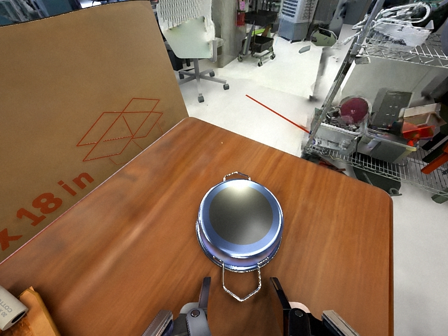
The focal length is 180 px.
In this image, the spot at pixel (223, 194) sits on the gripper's left.
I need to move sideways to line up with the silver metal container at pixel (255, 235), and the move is 15 millimeters right.
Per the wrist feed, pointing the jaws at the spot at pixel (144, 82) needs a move up.
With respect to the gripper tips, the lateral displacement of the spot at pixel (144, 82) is 142 millimeters left.
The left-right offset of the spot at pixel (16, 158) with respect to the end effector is 234 millimeters left.
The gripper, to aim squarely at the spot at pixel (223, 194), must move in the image up.
